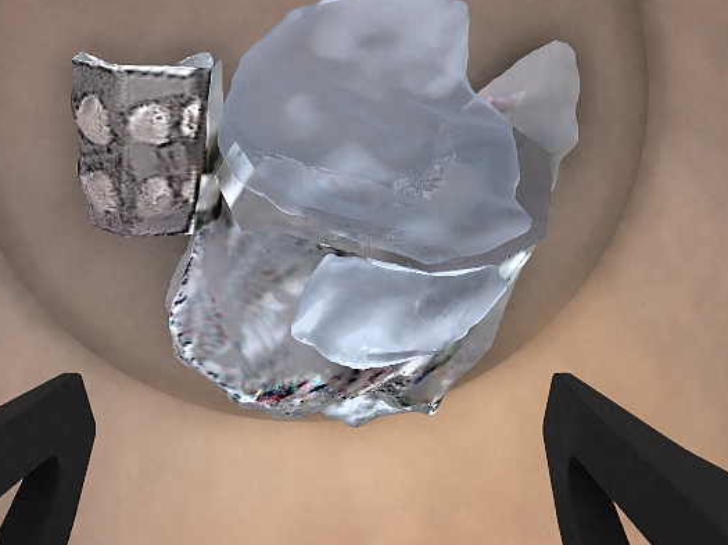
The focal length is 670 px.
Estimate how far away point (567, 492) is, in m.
0.109
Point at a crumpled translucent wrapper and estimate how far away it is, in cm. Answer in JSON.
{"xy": [388, 110], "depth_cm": 15.9}
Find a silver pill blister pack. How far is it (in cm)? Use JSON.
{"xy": [133, 171], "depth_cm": 16.1}
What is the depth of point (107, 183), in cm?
16.1
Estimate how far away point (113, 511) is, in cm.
19.9
